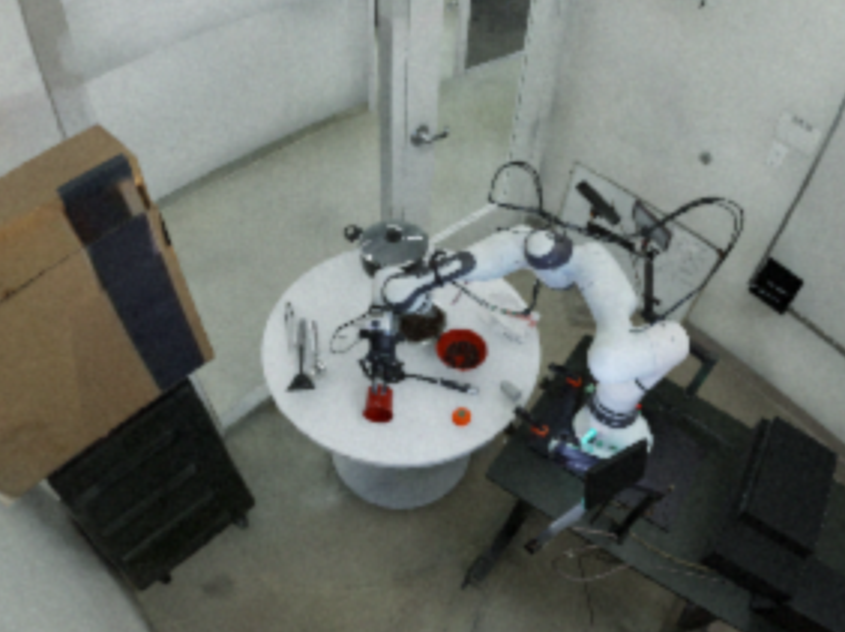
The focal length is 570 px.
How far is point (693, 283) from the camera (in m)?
2.604
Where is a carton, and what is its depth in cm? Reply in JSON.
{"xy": [127, 307], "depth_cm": 117.1}
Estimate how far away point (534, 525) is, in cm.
221.6
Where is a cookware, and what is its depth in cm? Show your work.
Location: (391, 247)
Edges: (359, 242), (428, 242)
Size in the image = 428 − 359 = 69 px
Physical size ≈ 23.9 cm
Depth = focal length × physical size / size in the image = 570 × 23.9 / 69 = 197.4 cm
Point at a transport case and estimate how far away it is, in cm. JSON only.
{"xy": [142, 528], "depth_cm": 164.9}
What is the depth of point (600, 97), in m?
2.423
